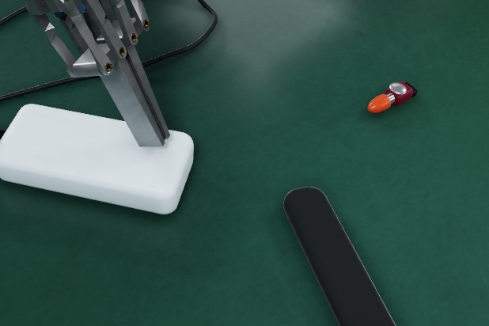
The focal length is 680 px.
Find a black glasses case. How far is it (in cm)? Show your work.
Location: (348, 295)
Endpoints: (319, 285), (362, 264)
Size in pixels = sqrt((362 - 319)^2 + (285 - 264)^2) = 48 px
True size ≈ 3.3 cm
Depth = focal length * true size / size in pixels = 680 * 3.3 / 48 = 46.8 cm
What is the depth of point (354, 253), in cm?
46.7
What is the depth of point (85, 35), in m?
0.421
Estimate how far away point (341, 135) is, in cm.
56.8
